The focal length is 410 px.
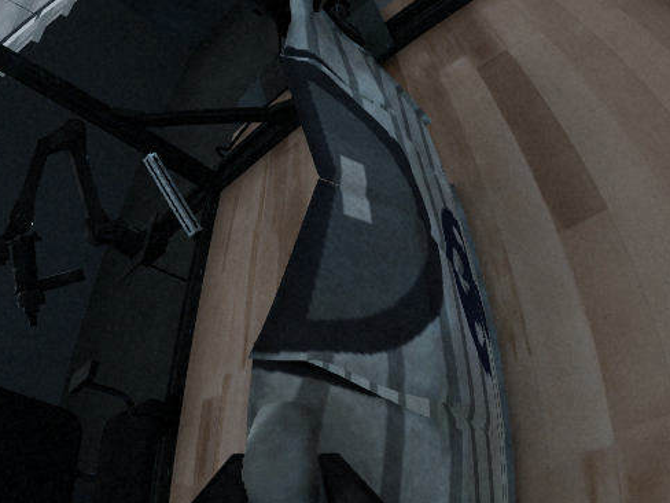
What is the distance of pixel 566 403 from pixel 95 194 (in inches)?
38.34

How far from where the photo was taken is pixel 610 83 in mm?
285

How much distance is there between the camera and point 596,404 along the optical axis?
8.02 inches

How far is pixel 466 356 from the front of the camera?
161 millimetres

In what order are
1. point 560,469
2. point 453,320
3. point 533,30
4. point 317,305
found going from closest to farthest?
point 317,305 → point 453,320 → point 560,469 → point 533,30

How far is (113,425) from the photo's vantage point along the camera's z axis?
1.223 meters

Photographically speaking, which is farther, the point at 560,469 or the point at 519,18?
the point at 519,18

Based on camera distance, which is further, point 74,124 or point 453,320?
point 74,124

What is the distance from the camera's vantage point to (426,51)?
19.54 inches

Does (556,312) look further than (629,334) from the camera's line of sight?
Yes

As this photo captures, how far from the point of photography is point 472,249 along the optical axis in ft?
1.040

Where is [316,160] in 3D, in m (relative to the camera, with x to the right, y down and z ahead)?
(-0.007, -0.037, 0.165)

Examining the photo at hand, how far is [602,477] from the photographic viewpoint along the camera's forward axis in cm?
17.9

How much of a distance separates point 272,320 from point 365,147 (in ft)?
0.358

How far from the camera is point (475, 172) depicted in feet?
1.166

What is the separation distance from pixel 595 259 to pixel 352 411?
230 millimetres

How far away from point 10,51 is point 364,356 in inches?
28.78

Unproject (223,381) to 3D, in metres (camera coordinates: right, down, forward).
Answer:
(-0.135, 0.159, 0.473)

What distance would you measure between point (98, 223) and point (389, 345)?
90.6 cm

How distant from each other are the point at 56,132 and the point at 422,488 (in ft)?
3.295

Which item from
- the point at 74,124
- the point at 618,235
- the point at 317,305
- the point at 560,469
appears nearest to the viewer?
the point at 317,305

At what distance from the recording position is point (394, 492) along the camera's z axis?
9.4 cm

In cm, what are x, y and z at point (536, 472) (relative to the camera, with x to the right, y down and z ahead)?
(12.8, 13.0, 20.8)
